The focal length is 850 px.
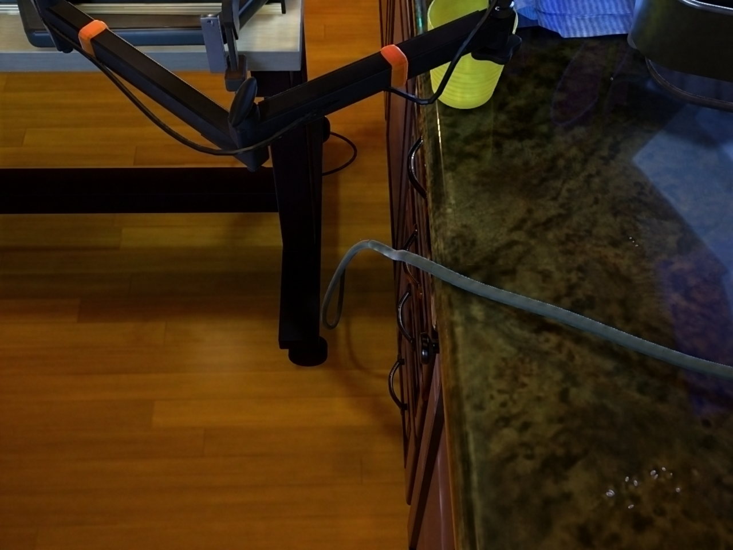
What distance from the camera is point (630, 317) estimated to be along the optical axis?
0.658 metres

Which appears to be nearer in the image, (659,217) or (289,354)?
(659,217)

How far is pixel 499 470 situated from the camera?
0.591 metres

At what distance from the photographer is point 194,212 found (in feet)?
5.451

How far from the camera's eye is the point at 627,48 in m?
0.817

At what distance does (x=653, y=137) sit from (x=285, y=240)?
3.022ft

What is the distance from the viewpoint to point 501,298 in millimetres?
635

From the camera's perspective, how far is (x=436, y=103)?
30.62 inches

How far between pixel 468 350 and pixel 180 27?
1.576 feet

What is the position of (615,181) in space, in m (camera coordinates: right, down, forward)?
(0.214, -0.080, 0.730)

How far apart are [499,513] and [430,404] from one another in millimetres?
336

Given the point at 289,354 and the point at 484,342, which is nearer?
the point at 484,342

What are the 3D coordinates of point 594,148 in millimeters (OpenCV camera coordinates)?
(201, -112, 750)

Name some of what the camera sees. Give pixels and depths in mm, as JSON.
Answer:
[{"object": "grey power cord", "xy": [698, 364], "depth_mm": 583}]

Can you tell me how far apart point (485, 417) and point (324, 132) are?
1.363 m

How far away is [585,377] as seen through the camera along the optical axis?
629 mm

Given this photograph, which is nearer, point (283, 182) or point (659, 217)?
point (659, 217)

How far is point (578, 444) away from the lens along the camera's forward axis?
601 mm
